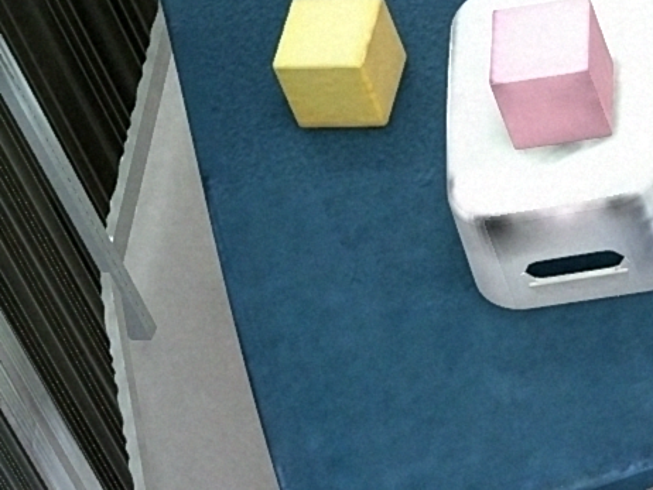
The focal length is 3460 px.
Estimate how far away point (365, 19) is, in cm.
253.4
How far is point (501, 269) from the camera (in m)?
2.38
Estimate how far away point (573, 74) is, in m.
2.31
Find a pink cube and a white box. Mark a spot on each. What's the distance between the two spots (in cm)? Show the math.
Pink cube: pixel (537, 64), depth ≈ 232.3 cm
White box: pixel (539, 211), depth ≈ 233.6 cm
Difference in the image plane ≈ 9.9 cm
Depth difference = 233.6 − 232.3 = 1.3 cm
Straight-line distance = √(difference in the image plane² + depth difference²) = √(9.9² + 1.3²) = 10.0 cm
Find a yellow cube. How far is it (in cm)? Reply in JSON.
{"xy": [342, 85], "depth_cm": 252.6}
